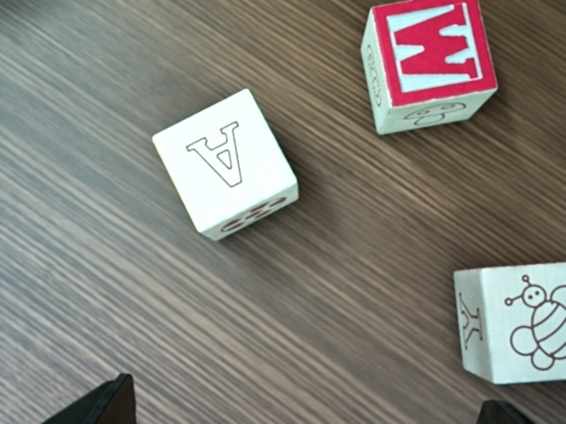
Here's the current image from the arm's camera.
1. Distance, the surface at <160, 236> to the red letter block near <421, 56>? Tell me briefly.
Roughly 9.7 centimeters.
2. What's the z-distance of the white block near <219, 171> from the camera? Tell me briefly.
Roughly 16.4 centimeters.
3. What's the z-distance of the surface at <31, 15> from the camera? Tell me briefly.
About 20.6 centimeters.
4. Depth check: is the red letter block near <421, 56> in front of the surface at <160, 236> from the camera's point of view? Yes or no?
Yes.
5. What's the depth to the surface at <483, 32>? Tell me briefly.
Approximately 16.8 centimeters.
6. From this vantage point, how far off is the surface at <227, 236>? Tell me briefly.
I'd estimate 19.4 centimeters.
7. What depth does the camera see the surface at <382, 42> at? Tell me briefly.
It's roughly 16.9 centimeters from the lens.
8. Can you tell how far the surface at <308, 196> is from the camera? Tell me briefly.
It's roughly 19.5 centimeters from the lens.
